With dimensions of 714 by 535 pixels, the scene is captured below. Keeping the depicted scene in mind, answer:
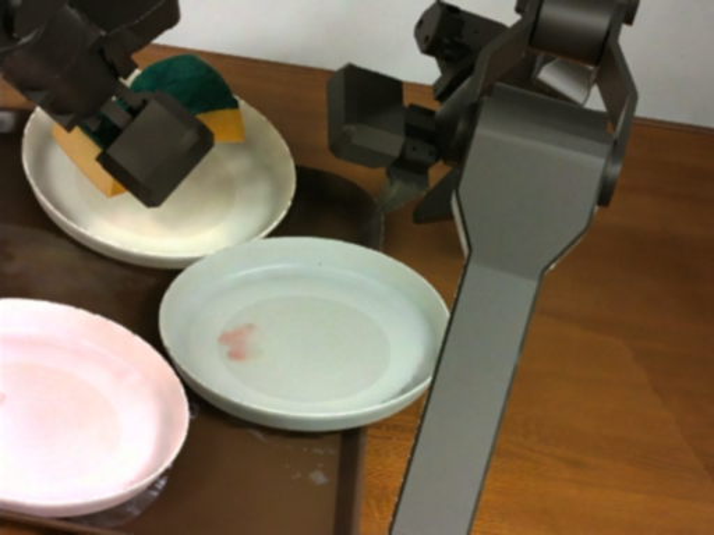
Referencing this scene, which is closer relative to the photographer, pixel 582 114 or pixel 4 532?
pixel 582 114

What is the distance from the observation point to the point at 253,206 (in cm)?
178.8

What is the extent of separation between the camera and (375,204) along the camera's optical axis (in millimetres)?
1816

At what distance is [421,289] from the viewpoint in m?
1.709

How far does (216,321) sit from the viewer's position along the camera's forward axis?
5.546 feet

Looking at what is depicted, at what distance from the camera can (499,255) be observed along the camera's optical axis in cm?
129.5

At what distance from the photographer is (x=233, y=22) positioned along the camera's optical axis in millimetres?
1944

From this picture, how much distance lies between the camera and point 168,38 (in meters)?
1.950

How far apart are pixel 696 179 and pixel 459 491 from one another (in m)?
0.724

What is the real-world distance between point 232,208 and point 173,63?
105mm

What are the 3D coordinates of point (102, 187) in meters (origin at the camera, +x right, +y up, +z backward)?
(-0.163, 0.051, -1.697)

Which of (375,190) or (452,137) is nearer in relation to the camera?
(452,137)

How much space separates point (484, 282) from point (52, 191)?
53.8cm

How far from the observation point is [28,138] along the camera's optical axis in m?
1.771

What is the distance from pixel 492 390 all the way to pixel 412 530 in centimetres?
7.8

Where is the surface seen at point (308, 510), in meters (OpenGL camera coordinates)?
(-0.029, -0.144, -1.571)

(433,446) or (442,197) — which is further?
(442,197)
